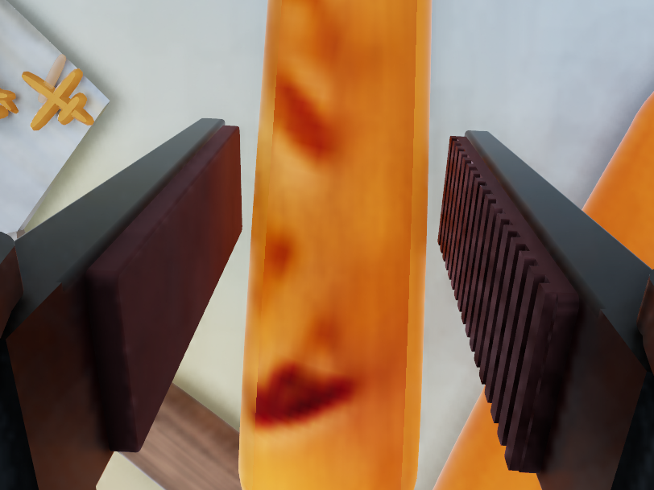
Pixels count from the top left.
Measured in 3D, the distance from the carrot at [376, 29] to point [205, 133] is 0.033 m.
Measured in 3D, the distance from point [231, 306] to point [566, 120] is 0.111 m.
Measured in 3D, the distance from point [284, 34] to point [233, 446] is 0.135 m.
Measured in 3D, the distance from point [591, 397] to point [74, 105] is 0.167 m.
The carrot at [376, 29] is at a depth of 0.103 m.
